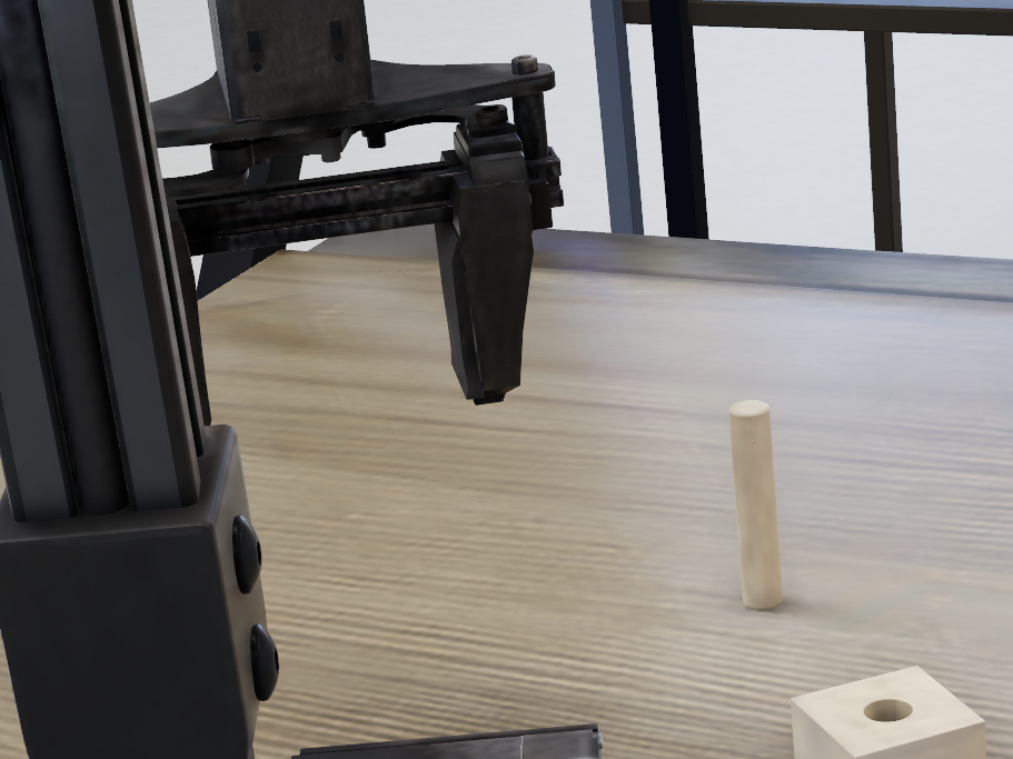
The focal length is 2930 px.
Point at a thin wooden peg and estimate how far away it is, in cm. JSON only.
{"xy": [756, 443], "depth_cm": 65.1}
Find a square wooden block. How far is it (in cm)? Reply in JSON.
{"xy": [875, 735], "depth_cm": 57.6}
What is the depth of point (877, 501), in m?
0.72
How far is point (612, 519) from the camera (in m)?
0.72
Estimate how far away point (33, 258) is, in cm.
30.6
